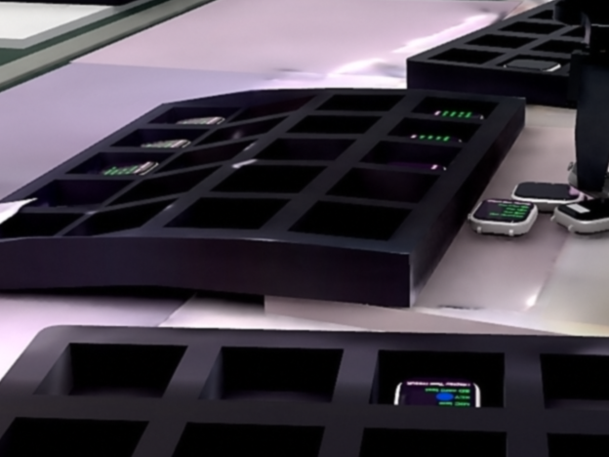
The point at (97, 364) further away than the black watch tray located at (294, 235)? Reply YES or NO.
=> NO.
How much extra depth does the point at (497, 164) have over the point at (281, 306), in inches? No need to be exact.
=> 8 in.
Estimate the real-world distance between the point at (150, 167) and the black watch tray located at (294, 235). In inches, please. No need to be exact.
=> 10 in.
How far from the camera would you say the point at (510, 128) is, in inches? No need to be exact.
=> 38 in.
